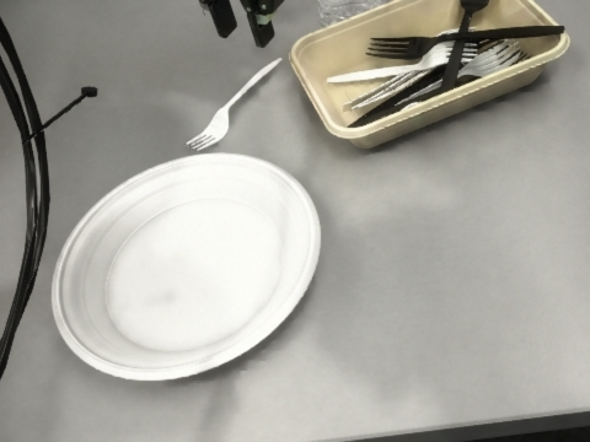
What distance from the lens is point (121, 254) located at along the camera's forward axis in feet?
2.024

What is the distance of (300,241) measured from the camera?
558mm

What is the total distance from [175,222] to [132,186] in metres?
0.053

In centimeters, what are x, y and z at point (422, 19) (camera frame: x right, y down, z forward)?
(12.5, -19.8, 68.8)

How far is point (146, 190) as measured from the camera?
63.5 centimetres

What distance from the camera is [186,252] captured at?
0.602 m

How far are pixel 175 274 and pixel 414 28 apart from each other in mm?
335

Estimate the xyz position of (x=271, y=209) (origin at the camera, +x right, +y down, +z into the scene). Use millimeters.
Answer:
(-21, -10, 603)

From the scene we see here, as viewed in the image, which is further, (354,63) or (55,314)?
(354,63)

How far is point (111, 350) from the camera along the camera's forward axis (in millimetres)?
533

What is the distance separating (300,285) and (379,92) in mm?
239

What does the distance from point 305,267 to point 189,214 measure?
0.146m

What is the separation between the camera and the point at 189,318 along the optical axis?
0.559 m

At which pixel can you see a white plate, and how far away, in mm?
(187,268), 591 mm

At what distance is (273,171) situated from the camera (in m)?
0.606

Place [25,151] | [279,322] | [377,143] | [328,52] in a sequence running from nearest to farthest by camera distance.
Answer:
[25,151]
[279,322]
[377,143]
[328,52]

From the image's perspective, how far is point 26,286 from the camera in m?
0.363

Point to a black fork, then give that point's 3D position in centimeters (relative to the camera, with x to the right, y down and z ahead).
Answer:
[452, 64], at (14.2, -14.1, 63.0)

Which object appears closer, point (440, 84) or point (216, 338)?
point (216, 338)
